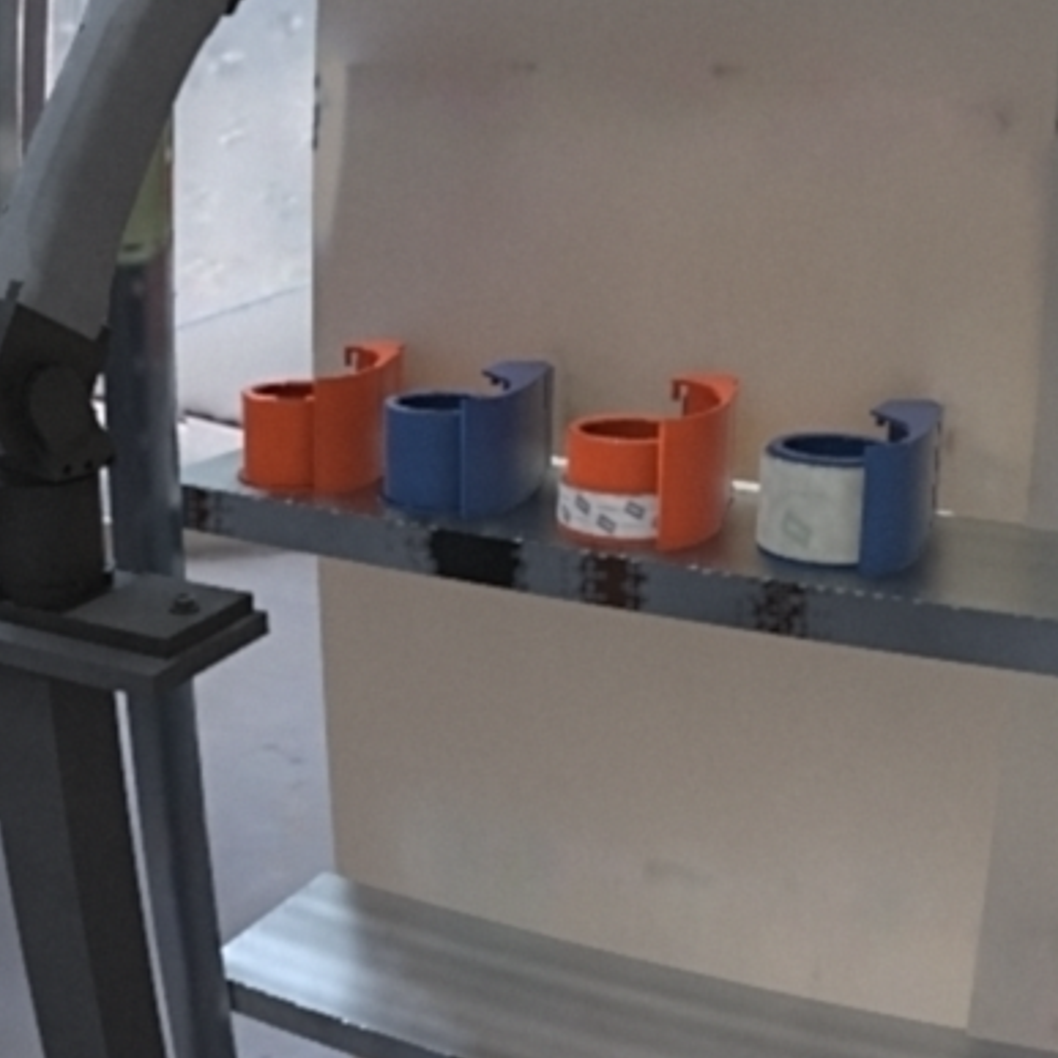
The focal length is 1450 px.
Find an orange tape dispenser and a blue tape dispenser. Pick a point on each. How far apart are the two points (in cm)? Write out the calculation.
Orange tape dispenser: pixel (643, 455), depth: about 82.1 cm
Blue tape dispenser: pixel (895, 523), depth: about 79.0 cm
Gap across the image: about 14.4 cm
Depth gap = 82.1 - 79.0 = 3.1 cm
Distance = sqrt(gap across the image^2 + depth gap^2) = sqrt(14.4^2 + 3.1^2) = 14.7 cm
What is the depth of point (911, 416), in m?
0.852
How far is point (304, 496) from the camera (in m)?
0.899
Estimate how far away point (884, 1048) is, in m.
0.959
